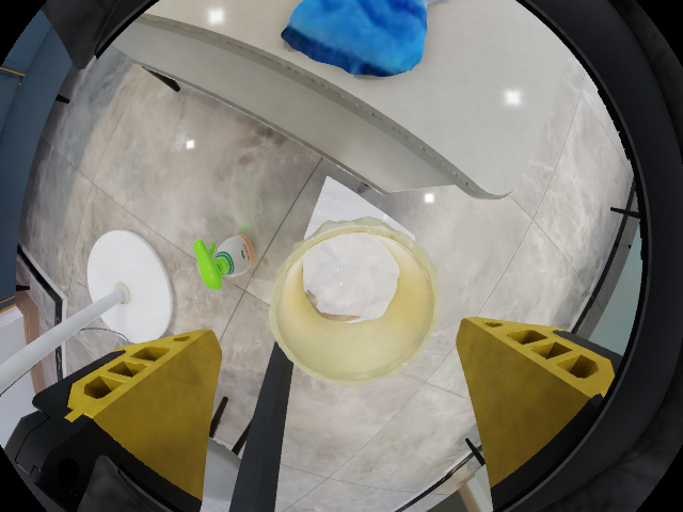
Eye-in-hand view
how far apart the cream waste bin at (297, 326) and the green-topped spray bottle at (239, 245)
No need to be exact. Tell me briefly. -> Estimated: 22cm.
Depth of the white pedestal fan at (142, 293) from the viewer? No need to be exact. Tell me briefly. -> Looks like 60cm.
How far is the spot at (110, 255) away from the white pedestal fan at (142, 293)? No need to be exact. Tell me briefly. -> It's about 16cm.
How far does the cream waste bin at (297, 326) lie from the point of view of this shot? No need to be exact. Tell me briefly. -> Around 44cm.
